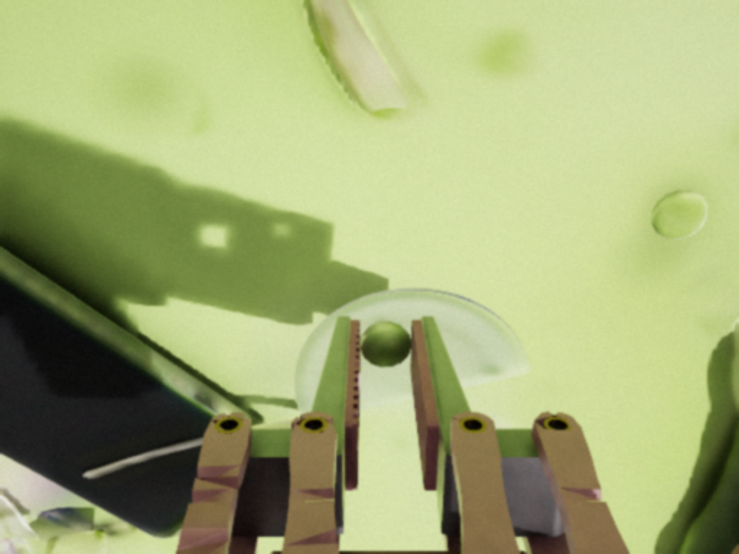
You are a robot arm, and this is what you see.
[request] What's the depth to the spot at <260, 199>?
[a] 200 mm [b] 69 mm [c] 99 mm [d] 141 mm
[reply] [a] 200 mm
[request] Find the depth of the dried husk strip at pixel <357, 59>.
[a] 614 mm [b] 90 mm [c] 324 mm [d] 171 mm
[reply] [d] 171 mm
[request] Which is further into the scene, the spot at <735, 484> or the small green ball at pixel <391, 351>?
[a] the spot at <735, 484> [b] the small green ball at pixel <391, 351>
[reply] [a] the spot at <735, 484>
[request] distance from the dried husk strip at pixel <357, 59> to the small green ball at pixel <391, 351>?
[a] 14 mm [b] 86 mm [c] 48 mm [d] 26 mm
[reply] [b] 86 mm
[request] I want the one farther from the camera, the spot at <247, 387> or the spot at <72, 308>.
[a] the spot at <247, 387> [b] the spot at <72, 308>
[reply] [a] the spot at <247, 387>
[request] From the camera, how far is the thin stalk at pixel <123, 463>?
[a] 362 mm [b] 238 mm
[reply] [b] 238 mm
